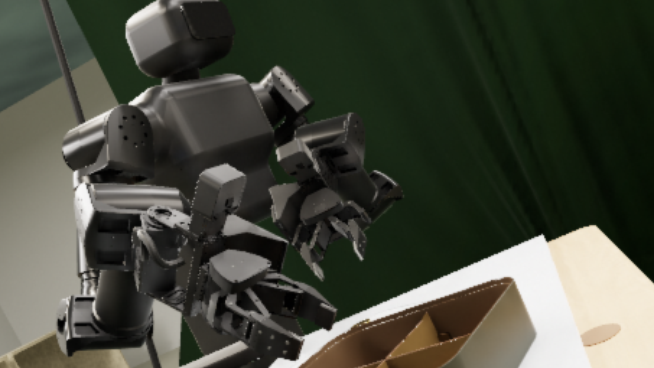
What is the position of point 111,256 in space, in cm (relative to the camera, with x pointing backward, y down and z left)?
(-85.3, 8.6, 25.1)

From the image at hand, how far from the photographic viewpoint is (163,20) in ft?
4.166

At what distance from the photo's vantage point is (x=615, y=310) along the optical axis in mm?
747

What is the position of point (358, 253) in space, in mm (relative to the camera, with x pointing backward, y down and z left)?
(-1115, 110, -51)

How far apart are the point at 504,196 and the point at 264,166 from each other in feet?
2.897

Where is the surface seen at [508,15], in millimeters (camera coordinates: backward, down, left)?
(-1954, -448, -490)

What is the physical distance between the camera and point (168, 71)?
4.345 ft

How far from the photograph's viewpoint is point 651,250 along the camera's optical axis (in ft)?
6.230

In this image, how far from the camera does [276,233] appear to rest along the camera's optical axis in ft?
7.703

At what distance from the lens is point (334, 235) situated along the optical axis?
1.210 m

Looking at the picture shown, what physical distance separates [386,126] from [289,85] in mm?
703

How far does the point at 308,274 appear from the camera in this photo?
2.343 metres

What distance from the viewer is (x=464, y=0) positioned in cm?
199.1

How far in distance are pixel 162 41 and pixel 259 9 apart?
1.046m

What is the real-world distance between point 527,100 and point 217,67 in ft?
3.120

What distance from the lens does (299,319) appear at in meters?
2.386

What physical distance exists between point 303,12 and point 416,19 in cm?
36.3

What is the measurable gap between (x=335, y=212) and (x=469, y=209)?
1.066 meters
